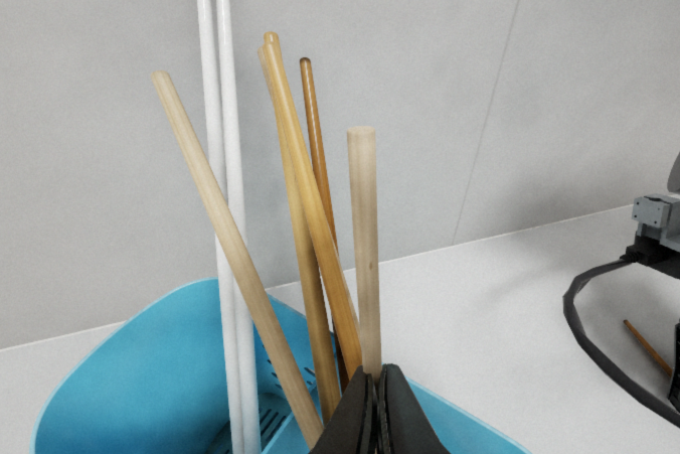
Lining up with the pale chopstick at pixel column 189, row 148 — what's the left/right and up/down move for the gripper?
left: 1.9 in and up: 2.2 in

Right or left: which way to slide the gripper toward the white chopstick at pixel column 224, row 12?
left

Test item: indicate whether the brown chopstick at pixel column 657, row 357 is located left or right of the gripper.
right

How far must the jaws travel forward to reach the level of the brown chopstick at pixel column 657, row 357?
~5.4 in

